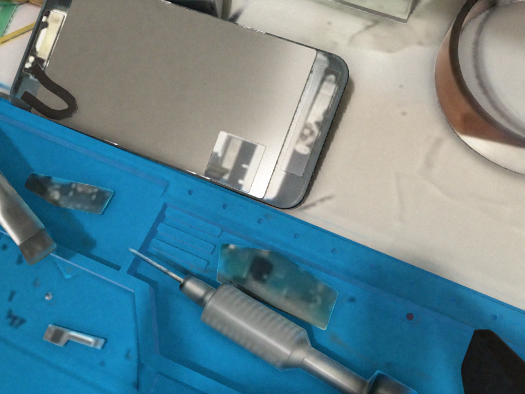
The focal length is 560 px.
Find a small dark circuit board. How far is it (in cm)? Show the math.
Position in the image: (67, 199)
Opposite edges: (24, 184), (108, 203)
Size in the image = √((108 − 24)² + (203 − 184)²) = 86 px
Actual size ≈ 3.6 cm
Depth = focal length × actual size ÷ size in the image = 560 × 3.6 ÷ 86 = 23.4 cm
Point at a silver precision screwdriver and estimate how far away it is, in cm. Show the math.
Position in the image: (229, 314)
Opposite edges: (252, 354), (276, 312)
Size in the image = √((276 − 252)² + (354 − 312)²) = 48 px
Actual size ≈ 1.6 cm
Depth = focal length × actual size ÷ size in the image = 560 × 1.6 ÷ 48 = 18.7 cm
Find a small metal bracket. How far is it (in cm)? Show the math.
Position in the image: (57, 332)
Opposite edges: (45, 332), (101, 348)
Size in the image = √((101 − 45)² + (348 − 332)²) = 58 px
Actual size ≈ 2.2 cm
Depth = focal length × actual size ÷ size in the image = 560 × 2.2 ÷ 58 = 21.2 cm
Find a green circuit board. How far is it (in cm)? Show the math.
Position in the image: (275, 283)
Opposite edges: (219, 254), (333, 306)
Size in the image = √((333 − 219)² + (306 − 254)²) = 125 px
Actual size ≈ 4.7 cm
Depth = focal length × actual size ÷ size in the image = 560 × 4.7 ÷ 125 = 21.1 cm
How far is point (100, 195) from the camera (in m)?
0.23
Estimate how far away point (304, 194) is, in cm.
22.0
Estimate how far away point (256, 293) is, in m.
0.21
